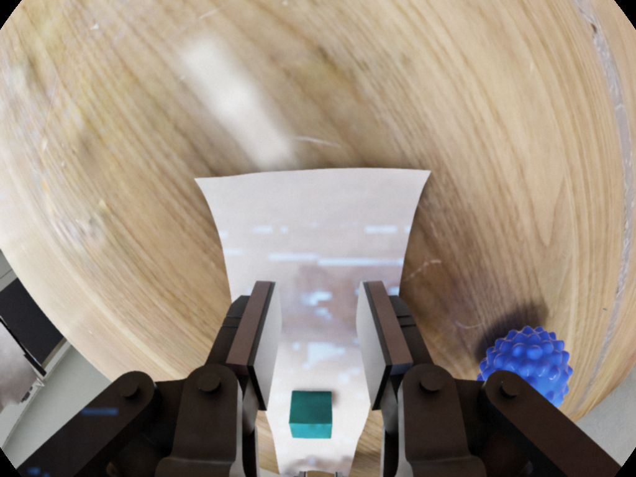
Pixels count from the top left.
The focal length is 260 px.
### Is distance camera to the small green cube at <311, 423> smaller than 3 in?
no

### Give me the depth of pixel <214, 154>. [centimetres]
roughly 9.3 cm

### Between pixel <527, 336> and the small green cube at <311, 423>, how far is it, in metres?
roughly 0.135 m

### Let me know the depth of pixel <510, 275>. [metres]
roughly 0.115 m

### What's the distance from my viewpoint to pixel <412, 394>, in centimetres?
roughly 4.3 cm

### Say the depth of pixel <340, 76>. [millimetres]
roughly 81 mm

